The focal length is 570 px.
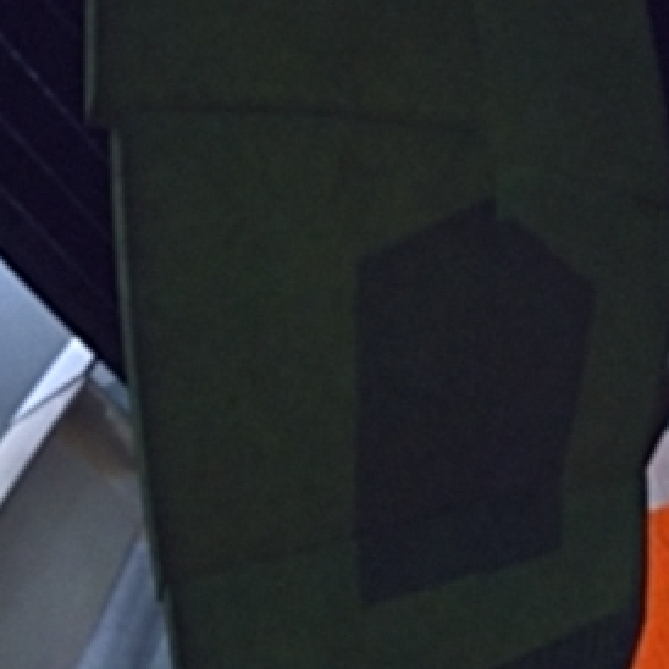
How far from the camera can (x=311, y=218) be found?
0.095m

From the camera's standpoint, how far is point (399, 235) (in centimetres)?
10.4

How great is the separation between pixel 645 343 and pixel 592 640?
91mm

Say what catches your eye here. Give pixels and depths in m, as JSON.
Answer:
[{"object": "green cloth", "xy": [443, 42], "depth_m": 0.104}]

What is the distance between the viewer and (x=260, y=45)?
8.6cm

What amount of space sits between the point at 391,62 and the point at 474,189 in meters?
0.030

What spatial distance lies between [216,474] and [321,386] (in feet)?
0.079

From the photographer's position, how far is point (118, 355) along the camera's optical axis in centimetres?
140.8

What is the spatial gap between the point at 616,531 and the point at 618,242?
0.284ft

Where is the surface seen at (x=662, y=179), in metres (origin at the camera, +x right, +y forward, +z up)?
(0.092, 0.141, 0.046)

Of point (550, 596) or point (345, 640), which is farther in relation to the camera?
point (550, 596)

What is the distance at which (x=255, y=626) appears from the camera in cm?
9.9

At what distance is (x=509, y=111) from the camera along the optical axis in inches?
4.45

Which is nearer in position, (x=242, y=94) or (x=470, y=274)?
(x=242, y=94)

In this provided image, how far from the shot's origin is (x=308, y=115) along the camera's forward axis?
0.308ft

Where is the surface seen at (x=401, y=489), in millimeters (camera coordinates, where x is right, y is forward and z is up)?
(14, 115, -32)

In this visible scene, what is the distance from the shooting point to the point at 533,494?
0.138m

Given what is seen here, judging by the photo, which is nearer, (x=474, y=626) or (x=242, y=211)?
(x=242, y=211)
